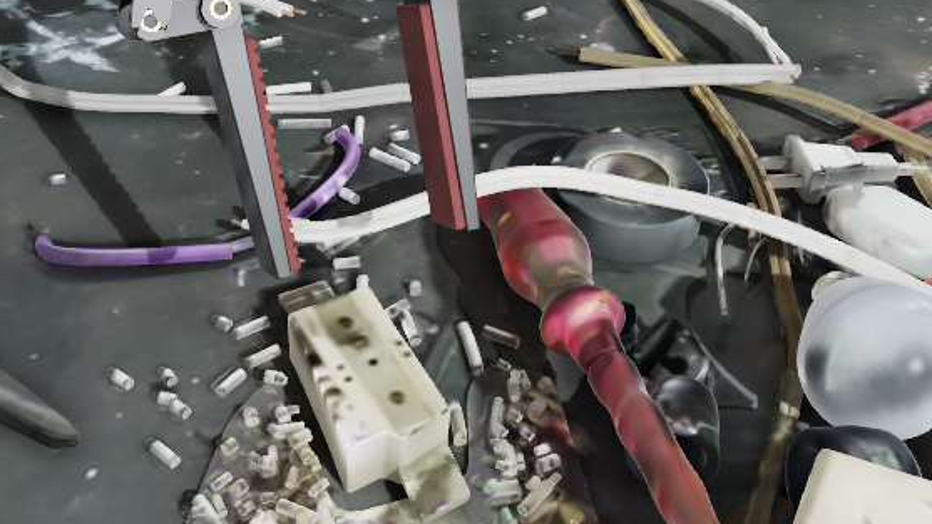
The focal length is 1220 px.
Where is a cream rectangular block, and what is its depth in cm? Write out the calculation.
Pixel: (357, 379)
Opposite edges: (318, 423), (429, 376)
Apparent size = √((429 - 318)² + (423 - 376)²) = 121 px
Actual size ≈ 4.1 cm
Distance from the camera = focal length · actual size / apparent size = 1220 · 4.1 / 121 = 41.3 cm
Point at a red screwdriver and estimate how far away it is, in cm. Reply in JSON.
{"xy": [573, 305], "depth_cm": 40.2}
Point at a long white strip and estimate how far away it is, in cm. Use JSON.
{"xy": [673, 76], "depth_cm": 54.7}
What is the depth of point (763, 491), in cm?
38.3
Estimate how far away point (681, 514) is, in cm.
33.3
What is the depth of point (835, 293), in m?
0.406
